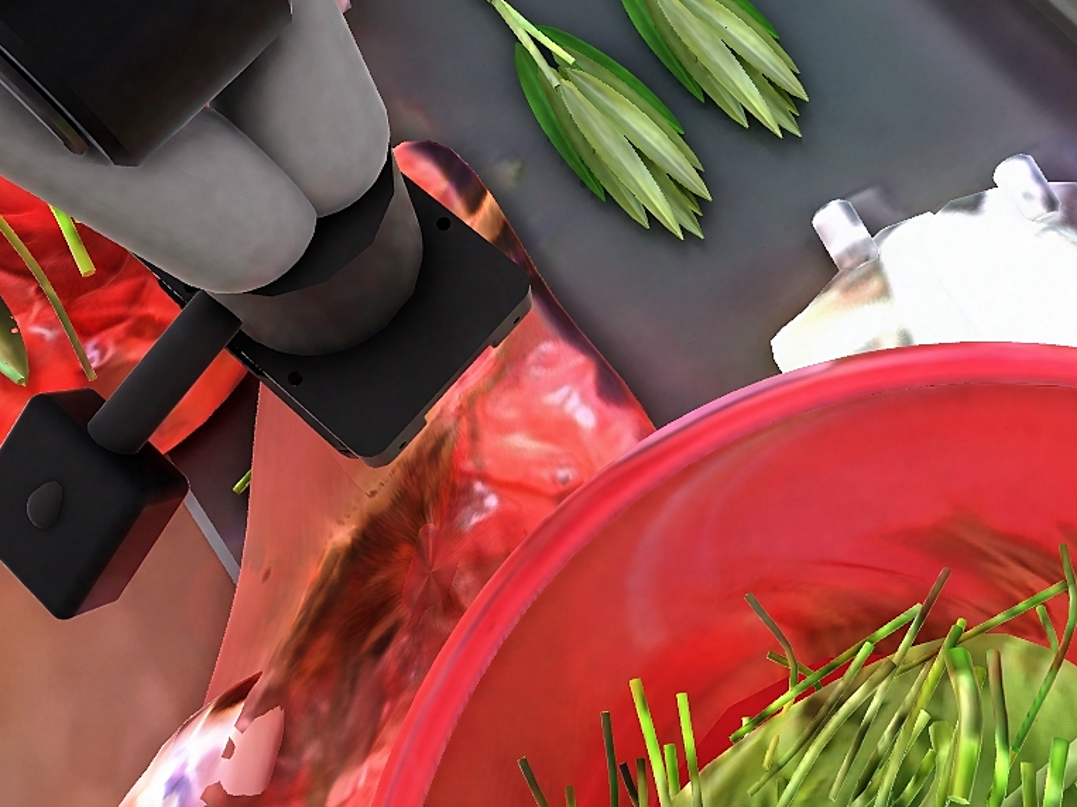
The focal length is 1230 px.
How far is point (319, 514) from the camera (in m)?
0.431
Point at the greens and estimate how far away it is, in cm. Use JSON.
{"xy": [922, 748], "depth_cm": 31.9}
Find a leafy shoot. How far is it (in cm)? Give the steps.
Position in the image: (597, 114)
Edge pixels: (561, 155), (637, 79)
Apparent size = √((637 − 561)² + (155 − 79)²) = 107 px
Physical size ≈ 4.6 cm
Depth = focal length × physical size ÷ apparent size = 1230 × 4.6 ÷ 107 = 52.9 cm
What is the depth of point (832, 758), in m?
0.322
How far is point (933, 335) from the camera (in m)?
0.441
